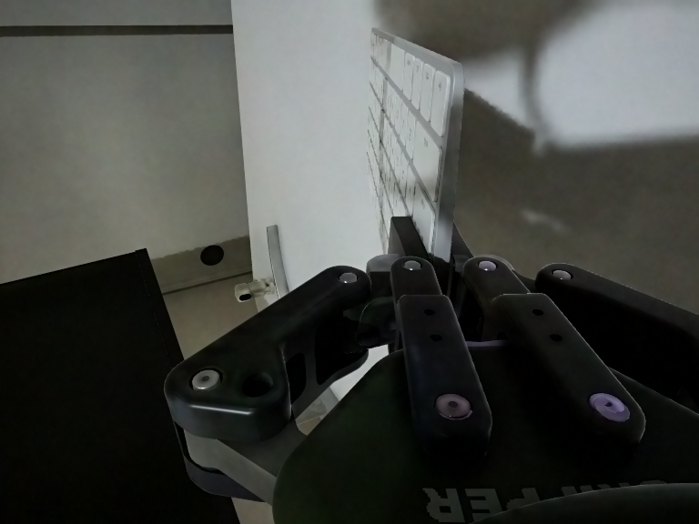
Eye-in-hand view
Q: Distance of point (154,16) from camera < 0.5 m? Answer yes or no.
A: No
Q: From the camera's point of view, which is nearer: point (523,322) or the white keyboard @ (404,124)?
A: Point (523,322)
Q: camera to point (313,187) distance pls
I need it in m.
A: 0.583 m
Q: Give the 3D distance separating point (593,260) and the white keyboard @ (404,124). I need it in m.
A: 0.149 m
